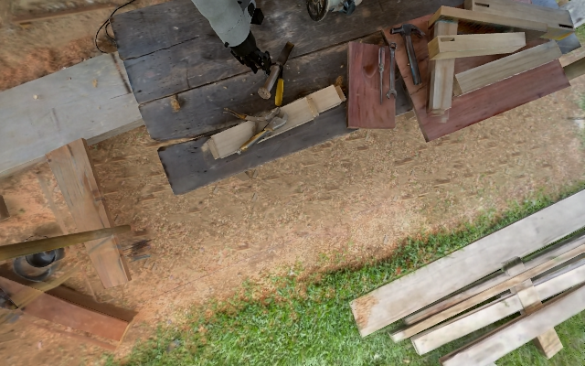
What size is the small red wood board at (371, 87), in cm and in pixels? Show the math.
True size: about 35.0 cm
Edges: (371, 44), (371, 129)
Size in the image = 129 - 44 = 85 px
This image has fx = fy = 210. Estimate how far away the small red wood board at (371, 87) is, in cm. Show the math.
Distance = focal length * true size / size in the image = 210 * 35.0 / 85 = 86.5 cm
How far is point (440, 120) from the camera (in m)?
0.865
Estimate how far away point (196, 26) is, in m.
0.806
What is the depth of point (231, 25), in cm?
50.9
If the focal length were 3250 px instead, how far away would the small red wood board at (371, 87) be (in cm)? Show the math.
Distance = focal length * true size / size in the image = 3250 * 35.0 / 85 = 1338.2 cm
